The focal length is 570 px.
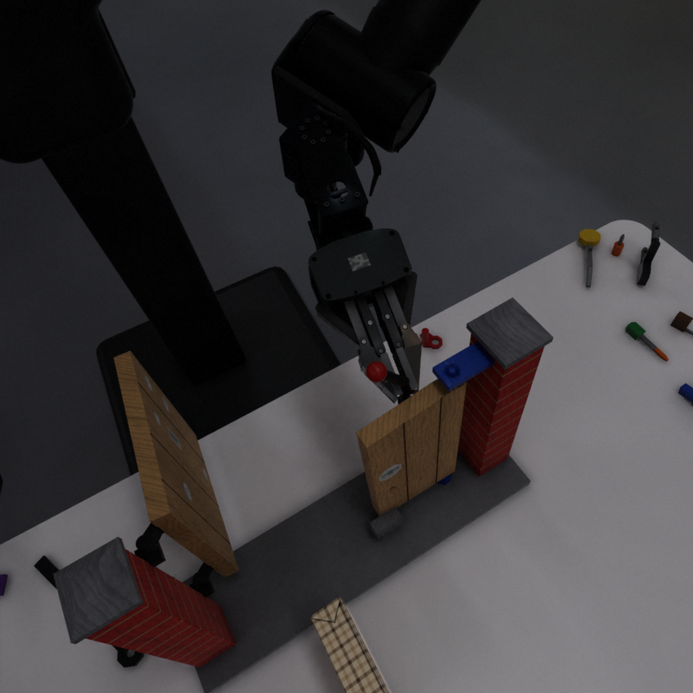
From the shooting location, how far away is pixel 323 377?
28.85 inches

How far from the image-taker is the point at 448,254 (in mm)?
1894

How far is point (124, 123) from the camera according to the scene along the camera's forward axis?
0.69 metres

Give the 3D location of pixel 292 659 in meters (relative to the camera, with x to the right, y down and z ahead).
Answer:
(-0.053, 0.308, 0.557)

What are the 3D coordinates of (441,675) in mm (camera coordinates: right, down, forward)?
(90, 312, 536)

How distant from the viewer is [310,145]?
464 millimetres

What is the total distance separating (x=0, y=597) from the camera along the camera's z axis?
62.2 centimetres

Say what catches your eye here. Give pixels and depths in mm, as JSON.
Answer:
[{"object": "gateway", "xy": [265, 613], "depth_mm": 573}, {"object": "yellow octagonal knob", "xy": [591, 237], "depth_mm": 793}, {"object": "dark grey pronged bracket", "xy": [653, 247], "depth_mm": 724}, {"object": "gate", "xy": [418, 433], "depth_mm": 478}, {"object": "tan plaid box", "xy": [363, 666], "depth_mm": 457}]

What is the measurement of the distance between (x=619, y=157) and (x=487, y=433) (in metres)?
1.92

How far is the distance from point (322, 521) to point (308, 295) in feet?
4.26

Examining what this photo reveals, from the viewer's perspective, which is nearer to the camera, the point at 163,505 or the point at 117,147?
the point at 163,505

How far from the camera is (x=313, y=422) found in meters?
0.70

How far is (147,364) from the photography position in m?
1.48

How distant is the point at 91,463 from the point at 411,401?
141.7 centimetres

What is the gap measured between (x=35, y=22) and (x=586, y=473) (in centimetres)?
73.3

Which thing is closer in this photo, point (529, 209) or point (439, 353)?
point (439, 353)

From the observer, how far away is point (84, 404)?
1.72 meters

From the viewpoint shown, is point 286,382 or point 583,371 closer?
point 583,371
